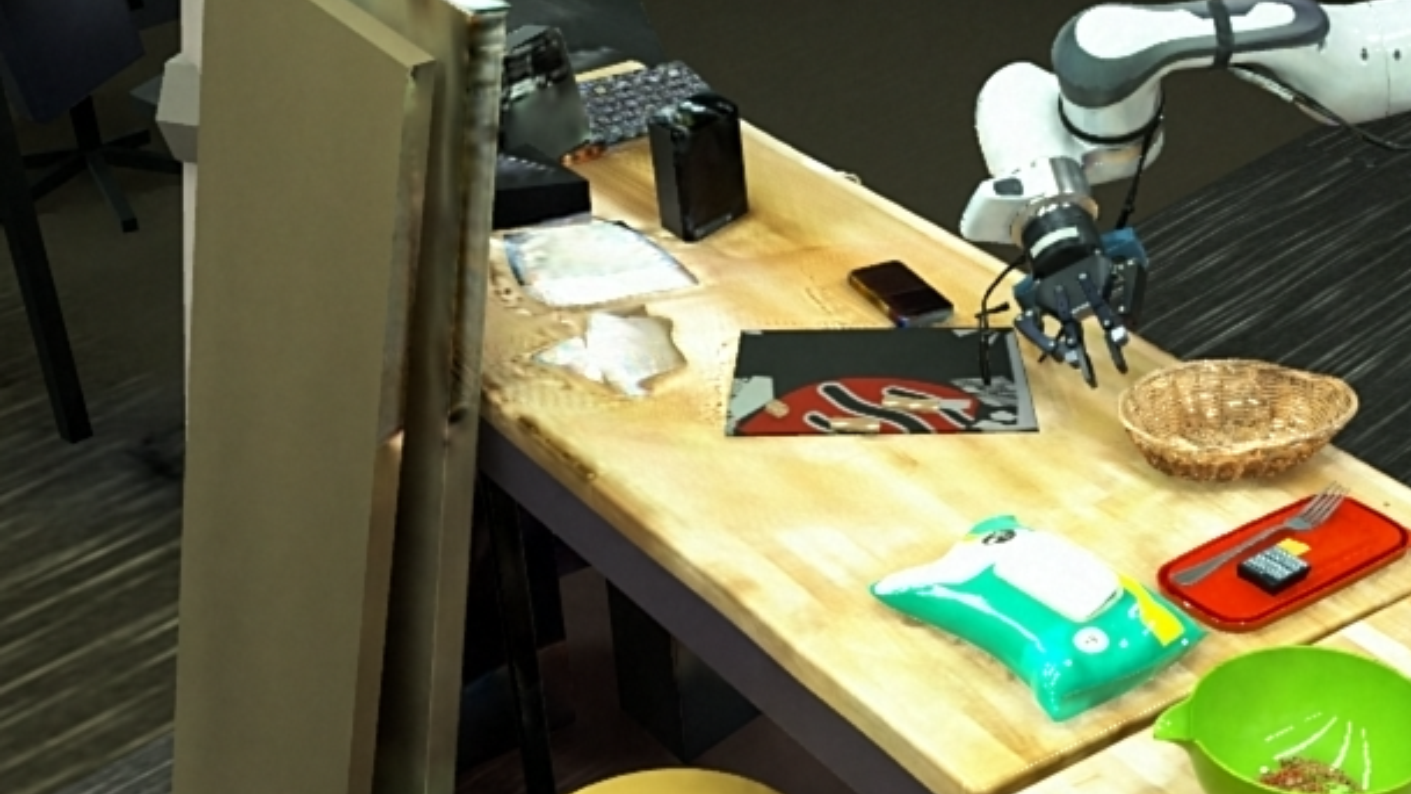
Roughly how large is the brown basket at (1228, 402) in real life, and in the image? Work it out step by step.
Real span ~ 20.9 cm
Edges: (1121, 421), (1348, 421)
Span in pixels = 1348 - 1121 = 227 px
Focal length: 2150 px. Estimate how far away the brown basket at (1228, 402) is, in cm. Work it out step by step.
Distance = focal length * real span / span in pixels = 2150 * 20.9 / 227 = 198.0 cm
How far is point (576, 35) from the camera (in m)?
3.014
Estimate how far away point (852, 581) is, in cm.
188.9
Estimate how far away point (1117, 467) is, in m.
2.040
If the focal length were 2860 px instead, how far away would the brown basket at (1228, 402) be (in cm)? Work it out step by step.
Distance = focal length * real span / span in pixels = 2860 * 20.9 / 227 = 263.3 cm
